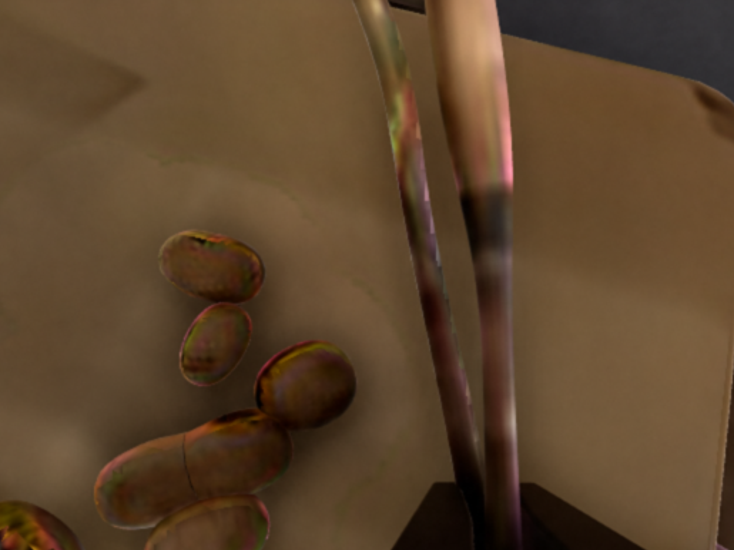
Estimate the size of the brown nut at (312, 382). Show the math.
True span: about 1.7 cm
Opposite edges: (259, 409), (352, 363)
Span in the image = sqrt((352 - 259)^2 + (409 - 363)^2) = 104 px
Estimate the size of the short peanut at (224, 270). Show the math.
True span: about 2.1 cm
Opposite edges: (159, 252), (263, 282)
Span in the image = sqrt((263 - 159)^2 + (282 - 252)^2) = 108 px
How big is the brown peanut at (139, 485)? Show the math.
True span: about 1.5 cm
Opposite edges: (94, 495), (189, 475)
Span in the image = sqrt((189 - 94)^2 + (495 - 475)^2) = 97 px
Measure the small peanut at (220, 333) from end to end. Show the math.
True span: about 1.6 cm
Opposite edges: (191, 383), (237, 306)
Span in the image = sqrt((237 - 191)^2 + (383 - 306)^2) = 90 px
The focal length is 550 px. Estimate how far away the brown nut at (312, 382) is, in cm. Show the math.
Distance from the camera = focal length * true span / span in the image = 550 * 1.7 / 104 = 9.0 cm
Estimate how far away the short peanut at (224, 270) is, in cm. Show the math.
Distance from the camera = focal length * true span / span in the image = 550 * 2.1 / 108 = 10.7 cm
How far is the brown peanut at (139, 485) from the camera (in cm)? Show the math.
Distance from the camera = focal length * true span / span in the image = 550 * 1.5 / 97 = 8.5 cm
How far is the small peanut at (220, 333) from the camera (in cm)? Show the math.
Distance from the camera = focal length * true span / span in the image = 550 * 1.6 / 90 = 9.8 cm
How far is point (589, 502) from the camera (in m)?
0.098
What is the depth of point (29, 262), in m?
0.116
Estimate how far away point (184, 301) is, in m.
0.113
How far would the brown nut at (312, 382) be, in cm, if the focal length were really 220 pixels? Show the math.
Distance from the camera = focal length * true span / span in the image = 220 * 1.7 / 104 = 3.6 cm
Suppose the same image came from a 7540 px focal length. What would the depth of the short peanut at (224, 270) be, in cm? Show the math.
Distance from the camera = focal length * true span / span in the image = 7540 * 2.1 / 108 = 146.6 cm
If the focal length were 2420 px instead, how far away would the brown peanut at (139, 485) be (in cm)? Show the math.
Distance from the camera = focal length * true span / span in the image = 2420 * 1.5 / 97 = 37.4 cm
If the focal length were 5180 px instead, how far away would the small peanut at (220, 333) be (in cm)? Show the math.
Distance from the camera = focal length * true span / span in the image = 5180 * 1.6 / 90 = 92.1 cm
